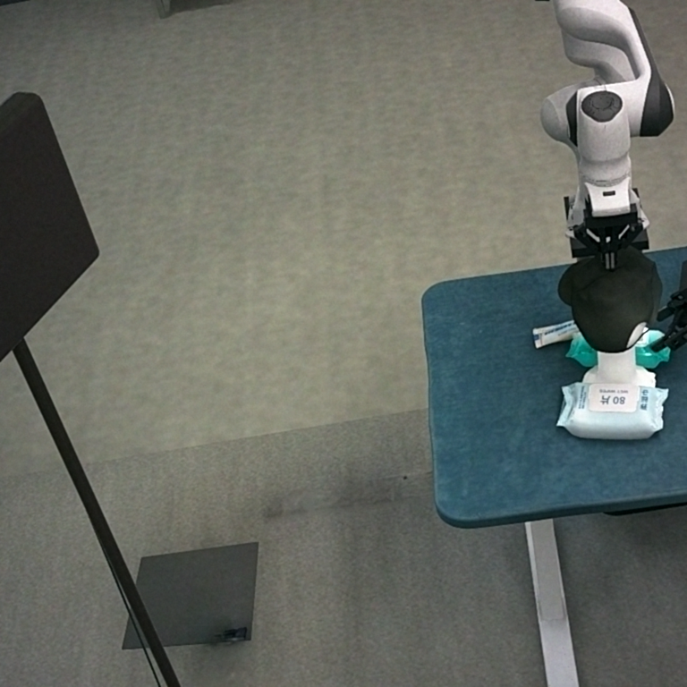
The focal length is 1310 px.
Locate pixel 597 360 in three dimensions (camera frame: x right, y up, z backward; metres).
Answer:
(0.515, -0.035, -2.642)

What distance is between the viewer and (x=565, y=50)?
267.2cm

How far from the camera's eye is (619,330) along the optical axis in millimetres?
2413

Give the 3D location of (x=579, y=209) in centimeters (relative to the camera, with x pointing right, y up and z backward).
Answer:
(52.3, 29.7, -289.8)

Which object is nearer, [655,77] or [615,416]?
[655,77]

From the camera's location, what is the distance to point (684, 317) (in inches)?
99.77

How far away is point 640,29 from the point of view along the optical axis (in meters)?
2.314

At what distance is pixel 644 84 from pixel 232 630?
175.6 cm

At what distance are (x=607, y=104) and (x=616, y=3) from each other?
267 mm

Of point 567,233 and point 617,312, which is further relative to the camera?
point 567,233

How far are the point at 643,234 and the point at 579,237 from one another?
2.015 feet

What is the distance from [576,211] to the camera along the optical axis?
2.906m

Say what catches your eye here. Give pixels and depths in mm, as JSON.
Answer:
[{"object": "dark cap", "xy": [606, 314], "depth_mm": 2412}, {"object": "light blue pack", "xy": [612, 403], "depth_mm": 2507}]

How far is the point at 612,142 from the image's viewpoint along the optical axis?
7.166ft

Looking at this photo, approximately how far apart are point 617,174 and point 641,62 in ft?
0.721

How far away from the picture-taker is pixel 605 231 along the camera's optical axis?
7.659 feet

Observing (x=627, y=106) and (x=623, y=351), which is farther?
(x=623, y=351)

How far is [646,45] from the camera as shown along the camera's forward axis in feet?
7.546
